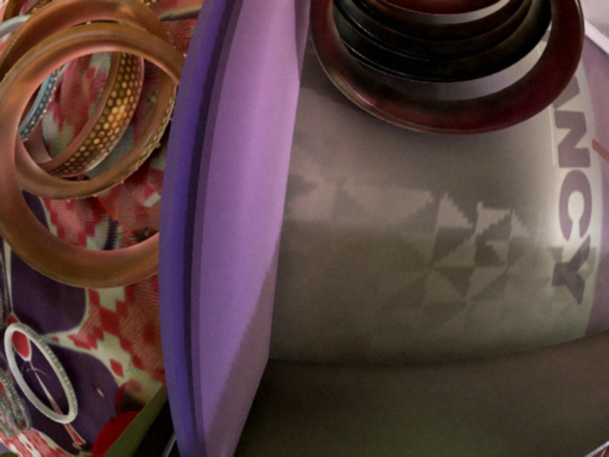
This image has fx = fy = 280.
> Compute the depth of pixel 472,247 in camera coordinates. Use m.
0.085 metres from the camera.
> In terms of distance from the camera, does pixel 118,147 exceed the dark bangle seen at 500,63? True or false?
true
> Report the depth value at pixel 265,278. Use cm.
Roughly 6.3 centimetres from the viewpoint.
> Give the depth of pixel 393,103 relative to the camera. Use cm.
It's roughly 7.6 centimetres from the lens.
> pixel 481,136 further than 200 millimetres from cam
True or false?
false
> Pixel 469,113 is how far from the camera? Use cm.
Around 7.1 centimetres.
